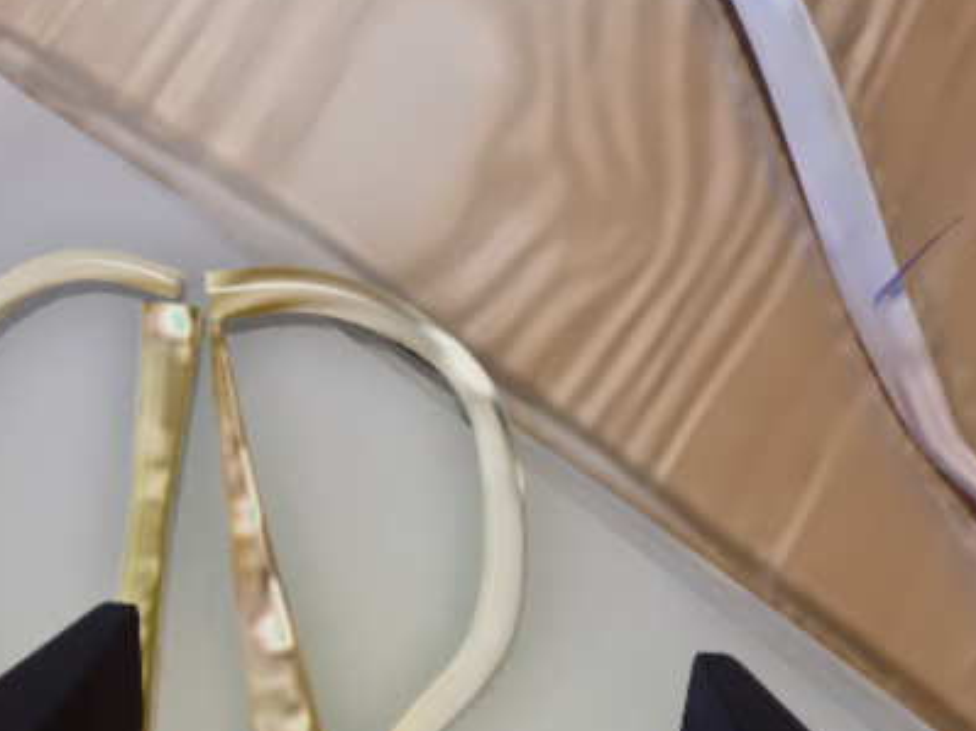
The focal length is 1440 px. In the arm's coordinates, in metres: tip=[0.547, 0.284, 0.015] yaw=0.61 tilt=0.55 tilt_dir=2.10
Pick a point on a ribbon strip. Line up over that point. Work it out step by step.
Ribbon strip: at (898, 333)
Going straight down, the gripper lands at: (389, 565)
Offset right in the picture ≈ 0.070 m
Offset up in the picture ≈ 0.039 m
Picture right, in the arm's axes = (cos(yaw), sin(yaw)) = (cos(0.61), sin(0.61)) = (0.820, 0.573)
Picture up, in the arm's axes = (-sin(yaw), cos(yaw)) = (-0.573, 0.820)
Move = offset right * picture right + offset up * picture up = 0.070 * (0.820, 0.573) + 0.039 * (-0.573, 0.820) = (0.035, 0.072) m
Target = tip + move = (0.547, 0.284) + (0.035, 0.072) = (0.582, 0.356) m
Distance to move = sqrt(0.035^2 + 0.072^2) = 0.080 m
Lined up before moving (within 0.02 m)? 0.080 >= 0.02, so no
